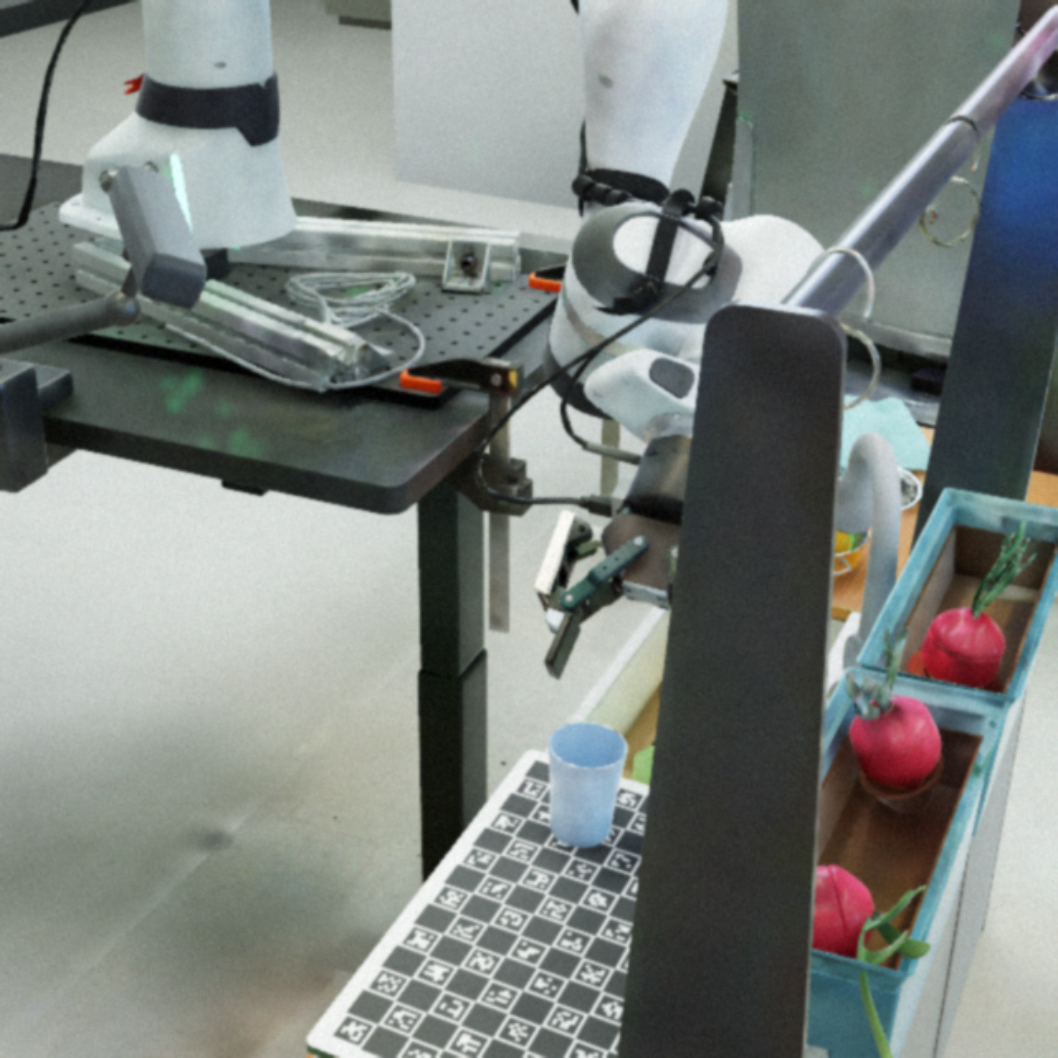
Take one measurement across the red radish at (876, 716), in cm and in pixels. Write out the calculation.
Physical size ≈ 4.2 cm
Edge pixels: (851, 724), (922, 702)
Size in the image = √((922 - 851)² + (724 - 702)²) = 74 px
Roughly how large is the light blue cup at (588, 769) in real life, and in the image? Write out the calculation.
Physical size ≈ 7.7 cm
Edge pixels: (588, 722), (588, 845)
Size in the image = 845 - 722 = 123 px
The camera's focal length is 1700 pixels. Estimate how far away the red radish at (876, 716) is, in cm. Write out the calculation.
Depth = focal length × physical size / size in the image = 1700 × 4.2 / 74 = 96.5 cm
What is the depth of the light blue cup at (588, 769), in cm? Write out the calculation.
Depth = focal length × physical size / size in the image = 1700 × 7.7 / 123 = 106.4 cm
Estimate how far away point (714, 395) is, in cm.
61.7
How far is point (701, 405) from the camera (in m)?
0.62
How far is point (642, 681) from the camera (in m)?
1.41
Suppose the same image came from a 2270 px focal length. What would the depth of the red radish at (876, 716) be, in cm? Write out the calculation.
Depth = focal length × physical size / size in the image = 2270 × 4.2 / 74 = 128.8 cm
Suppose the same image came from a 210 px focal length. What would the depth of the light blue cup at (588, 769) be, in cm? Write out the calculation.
Depth = focal length × physical size / size in the image = 210 × 7.7 / 123 = 13.1 cm
